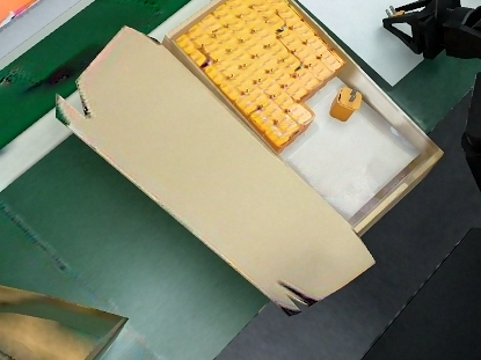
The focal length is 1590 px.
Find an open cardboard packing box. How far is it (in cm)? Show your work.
Pixel: (253, 212)
Opposite edges: (152, 37), (360, 238)
Apparent span = sqrt((360 - 152)**2 + (238 - 37)**2) = 289 px
Real span ~ 40.2 cm
Depth = focal length * real span / apparent span = 1590 * 40.2 / 289 = 221.2 cm
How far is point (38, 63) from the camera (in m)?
2.221
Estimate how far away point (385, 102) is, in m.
2.339
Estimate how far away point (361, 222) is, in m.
2.170
